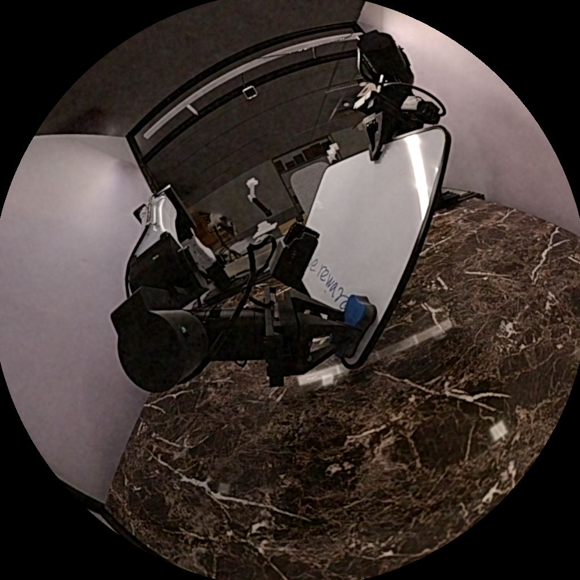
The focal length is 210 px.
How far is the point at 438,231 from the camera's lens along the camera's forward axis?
40.8 centimetres

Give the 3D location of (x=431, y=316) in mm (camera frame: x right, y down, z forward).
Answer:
(202, 37, 243)

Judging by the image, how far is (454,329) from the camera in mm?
205

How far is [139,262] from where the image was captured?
19.2 cm

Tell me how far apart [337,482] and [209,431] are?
20.4 centimetres

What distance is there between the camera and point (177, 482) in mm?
171

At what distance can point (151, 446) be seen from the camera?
0.242 metres

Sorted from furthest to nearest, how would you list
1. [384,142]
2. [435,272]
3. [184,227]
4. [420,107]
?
[184,227], [435,272], [384,142], [420,107]

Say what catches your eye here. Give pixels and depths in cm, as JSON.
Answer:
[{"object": "blue eraser", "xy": [359, 304], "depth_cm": 20.5}]

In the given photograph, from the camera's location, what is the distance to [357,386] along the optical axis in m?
0.221

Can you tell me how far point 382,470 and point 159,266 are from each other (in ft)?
0.969

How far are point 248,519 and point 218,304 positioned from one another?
62.7 cm

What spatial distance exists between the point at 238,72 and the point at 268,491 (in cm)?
108.2

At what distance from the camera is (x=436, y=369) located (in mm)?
181

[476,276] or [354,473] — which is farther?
[476,276]

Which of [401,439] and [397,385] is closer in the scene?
[401,439]

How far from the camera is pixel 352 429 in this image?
177 mm

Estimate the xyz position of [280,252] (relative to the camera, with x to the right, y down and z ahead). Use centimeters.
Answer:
(-0.8, -3.1, 16.7)
